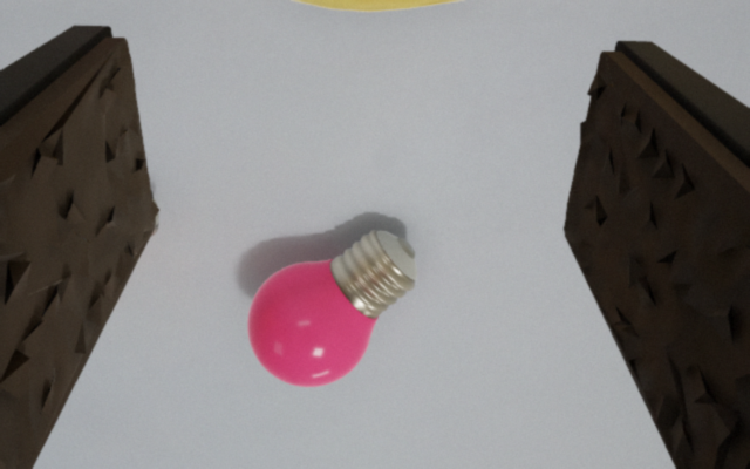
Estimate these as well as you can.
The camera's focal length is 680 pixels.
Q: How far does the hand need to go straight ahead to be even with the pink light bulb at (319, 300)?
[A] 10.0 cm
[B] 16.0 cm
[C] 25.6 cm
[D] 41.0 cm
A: A
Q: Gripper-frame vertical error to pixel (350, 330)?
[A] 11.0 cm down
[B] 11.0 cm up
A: A
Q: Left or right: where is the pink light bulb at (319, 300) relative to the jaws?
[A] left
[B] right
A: A
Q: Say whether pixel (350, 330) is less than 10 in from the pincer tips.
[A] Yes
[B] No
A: A
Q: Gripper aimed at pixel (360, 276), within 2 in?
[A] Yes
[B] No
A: B
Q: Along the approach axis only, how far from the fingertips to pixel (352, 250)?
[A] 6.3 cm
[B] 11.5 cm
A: B
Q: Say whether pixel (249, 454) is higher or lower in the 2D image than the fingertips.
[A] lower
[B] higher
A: A
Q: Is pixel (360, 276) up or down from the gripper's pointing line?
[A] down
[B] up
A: A
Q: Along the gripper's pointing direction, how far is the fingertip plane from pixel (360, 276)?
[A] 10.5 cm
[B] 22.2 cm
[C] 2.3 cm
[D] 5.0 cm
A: A
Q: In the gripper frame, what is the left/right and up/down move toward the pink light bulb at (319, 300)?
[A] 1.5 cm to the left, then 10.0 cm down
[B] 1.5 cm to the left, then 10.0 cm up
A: A
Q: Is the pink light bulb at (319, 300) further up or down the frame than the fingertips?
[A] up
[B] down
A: B
